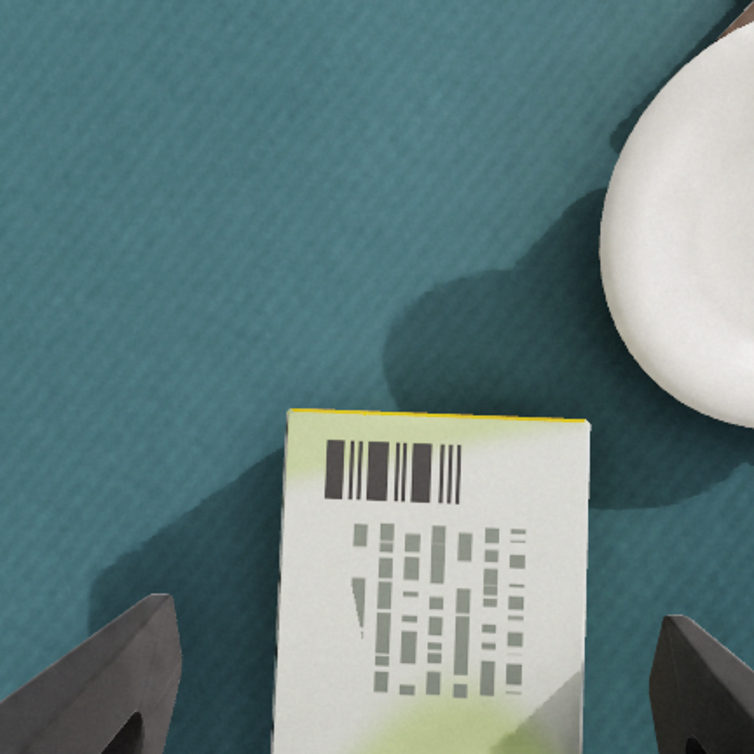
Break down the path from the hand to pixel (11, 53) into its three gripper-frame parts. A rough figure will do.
It's 3 in to the left, 3 in up and 3 in forward.
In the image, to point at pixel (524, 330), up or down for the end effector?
In the picture, up.
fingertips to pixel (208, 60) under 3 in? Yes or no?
No
